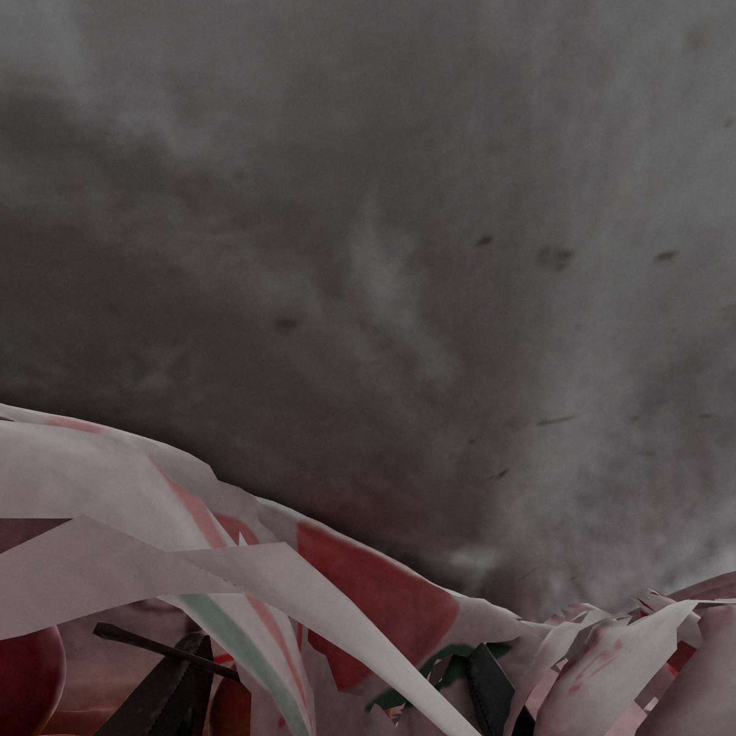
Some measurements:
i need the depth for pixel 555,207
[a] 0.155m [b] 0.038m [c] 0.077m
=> [c]
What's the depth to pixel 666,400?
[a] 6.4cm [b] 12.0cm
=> [b]
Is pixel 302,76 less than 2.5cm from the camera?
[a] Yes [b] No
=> [b]
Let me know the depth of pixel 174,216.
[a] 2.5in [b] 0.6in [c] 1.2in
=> [a]
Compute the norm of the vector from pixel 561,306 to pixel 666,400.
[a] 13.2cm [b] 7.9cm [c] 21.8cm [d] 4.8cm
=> [d]
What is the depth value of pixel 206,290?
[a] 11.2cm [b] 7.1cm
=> [b]
